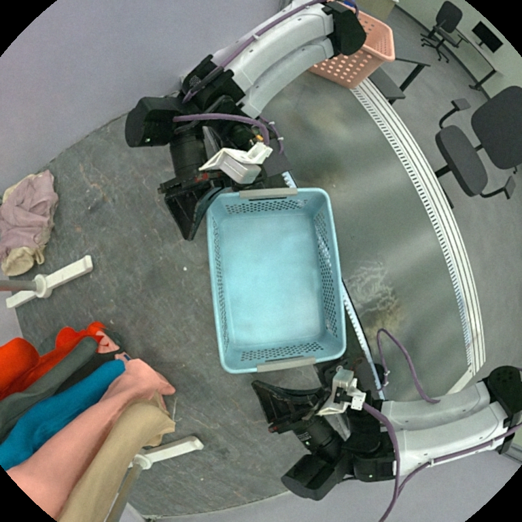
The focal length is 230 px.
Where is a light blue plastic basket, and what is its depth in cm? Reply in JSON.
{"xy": [277, 308], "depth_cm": 44.4}
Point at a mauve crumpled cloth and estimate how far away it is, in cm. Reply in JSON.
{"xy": [41, 201], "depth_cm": 35.9}
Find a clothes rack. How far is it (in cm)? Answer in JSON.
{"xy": [174, 447], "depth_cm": 36.8}
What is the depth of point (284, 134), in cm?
48.7
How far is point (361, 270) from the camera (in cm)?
46.9
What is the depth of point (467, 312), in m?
0.498
